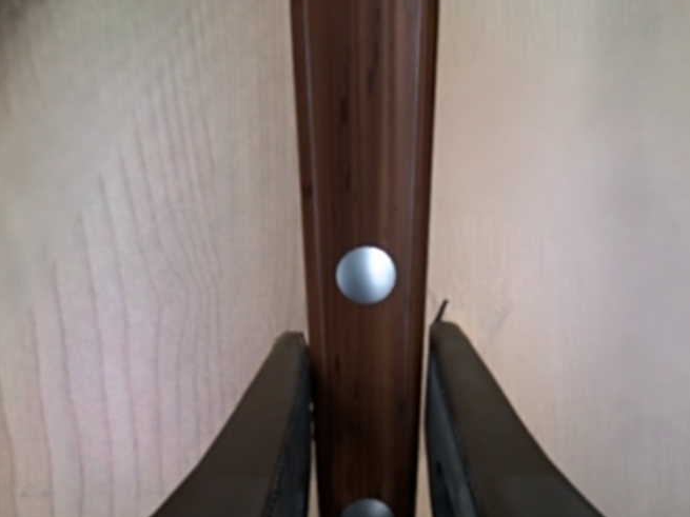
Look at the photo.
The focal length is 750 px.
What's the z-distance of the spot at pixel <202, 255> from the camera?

21.6 cm

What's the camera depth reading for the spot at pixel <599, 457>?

20.4 cm

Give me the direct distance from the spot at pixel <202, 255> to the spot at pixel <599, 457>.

12.4 cm

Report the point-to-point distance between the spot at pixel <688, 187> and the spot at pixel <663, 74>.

3.1 cm

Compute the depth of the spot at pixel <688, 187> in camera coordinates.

19.8 cm

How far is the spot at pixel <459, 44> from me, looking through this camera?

20.4 cm

